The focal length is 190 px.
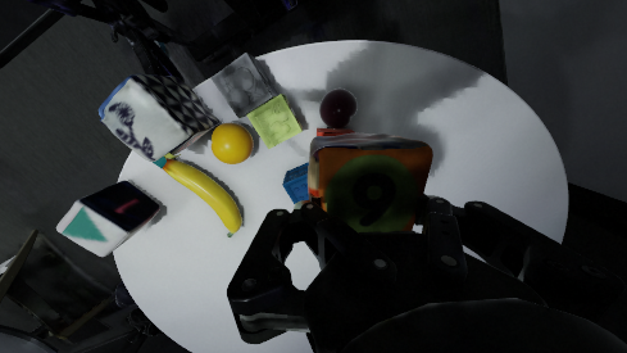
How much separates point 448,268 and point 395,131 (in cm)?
27.9

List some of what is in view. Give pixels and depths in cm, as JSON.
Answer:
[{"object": "black-and-white cube", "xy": [100, 226], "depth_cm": 28.4}, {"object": "gray block", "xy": [246, 81], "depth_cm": 23.0}, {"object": "yellow banana", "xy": [225, 206], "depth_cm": 32.7}, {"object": "lime green block", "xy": [275, 127], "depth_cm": 25.5}, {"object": "dark red toy plum", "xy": [330, 111], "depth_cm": 25.3}]

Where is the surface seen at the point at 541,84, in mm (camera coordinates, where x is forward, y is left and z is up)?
(804, -970, 391)

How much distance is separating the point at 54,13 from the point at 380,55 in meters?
0.412

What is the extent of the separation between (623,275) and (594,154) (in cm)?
45.2

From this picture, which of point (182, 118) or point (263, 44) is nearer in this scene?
point (182, 118)

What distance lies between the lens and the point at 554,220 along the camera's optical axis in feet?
1.275

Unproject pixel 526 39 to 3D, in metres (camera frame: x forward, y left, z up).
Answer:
(0.782, -0.881, 0.566)

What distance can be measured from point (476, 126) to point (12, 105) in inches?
76.91

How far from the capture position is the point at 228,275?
0.440 meters

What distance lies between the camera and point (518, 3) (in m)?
0.752

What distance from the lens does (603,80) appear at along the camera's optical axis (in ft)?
2.073

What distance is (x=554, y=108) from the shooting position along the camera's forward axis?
0.800 meters

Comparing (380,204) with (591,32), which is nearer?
(380,204)

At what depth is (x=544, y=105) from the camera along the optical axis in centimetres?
83.2

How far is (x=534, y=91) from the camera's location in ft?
2.773

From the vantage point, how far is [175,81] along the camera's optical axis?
0.256 m

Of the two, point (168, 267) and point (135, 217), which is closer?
point (135, 217)
